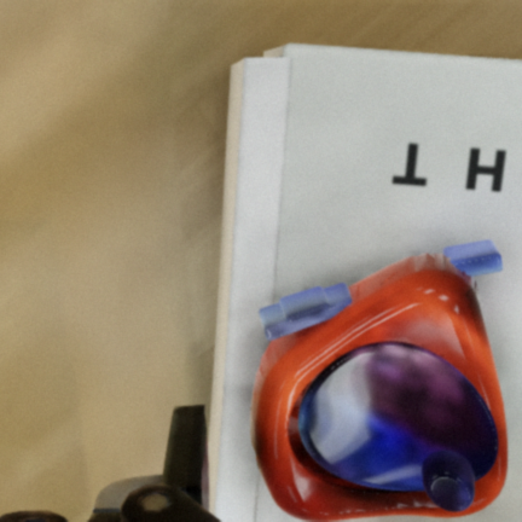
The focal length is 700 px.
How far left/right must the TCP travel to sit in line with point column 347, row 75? 0.5 centimeters to the left.
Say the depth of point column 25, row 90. Around 26.7 centimeters.
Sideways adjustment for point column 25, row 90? 10.7 centimeters to the left.
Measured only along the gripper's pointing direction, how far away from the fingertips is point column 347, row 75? Around 1.2 centimeters.
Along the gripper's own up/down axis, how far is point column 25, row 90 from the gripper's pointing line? 7.9 centimeters up.
